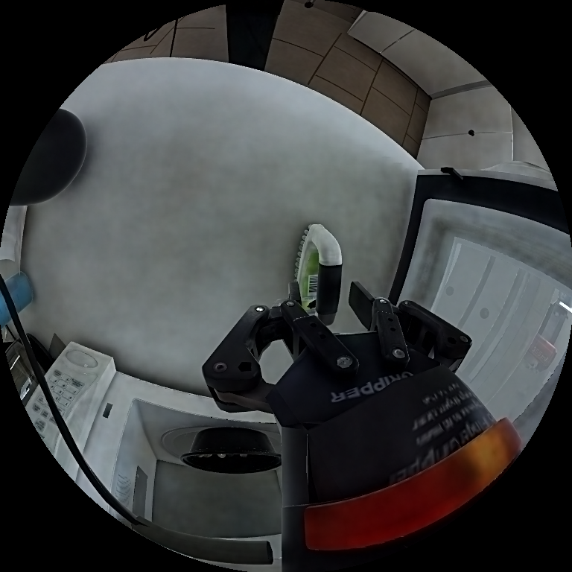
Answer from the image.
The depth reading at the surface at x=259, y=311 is 0.11 m.
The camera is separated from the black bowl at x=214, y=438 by 0.22 m.
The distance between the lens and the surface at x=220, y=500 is 0.27 m.
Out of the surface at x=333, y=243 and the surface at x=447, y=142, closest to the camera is the surface at x=333, y=243.
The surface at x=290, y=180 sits 0.18 m from the camera.
